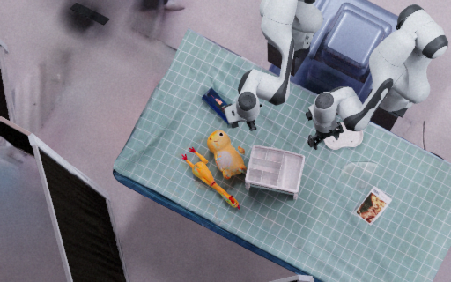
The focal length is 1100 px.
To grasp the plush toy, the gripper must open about 0.1 metres.
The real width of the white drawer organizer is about 0.2 metres.
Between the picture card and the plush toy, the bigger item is the plush toy.
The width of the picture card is 0.1 metres.
